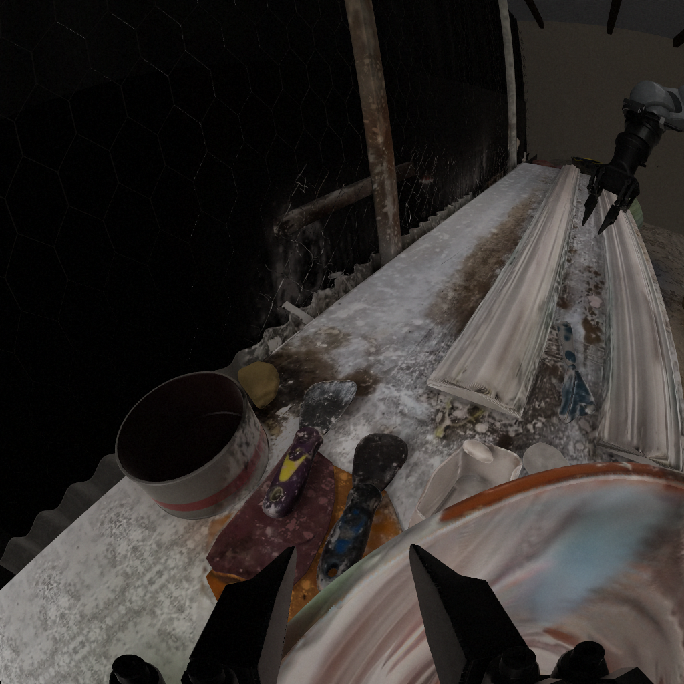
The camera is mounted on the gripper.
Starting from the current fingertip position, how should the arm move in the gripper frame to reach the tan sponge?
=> left by 5 inches, up by 1 inch, forward by 14 inches
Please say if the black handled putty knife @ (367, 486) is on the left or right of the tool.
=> right
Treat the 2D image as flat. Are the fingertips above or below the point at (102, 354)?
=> below
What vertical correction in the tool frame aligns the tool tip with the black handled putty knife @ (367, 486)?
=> down by 3 inches
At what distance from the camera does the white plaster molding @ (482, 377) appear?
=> approximately 16 inches
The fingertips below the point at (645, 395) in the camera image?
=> yes
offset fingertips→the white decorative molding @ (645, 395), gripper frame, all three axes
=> right by 15 inches, up by 0 inches, forward by 9 inches
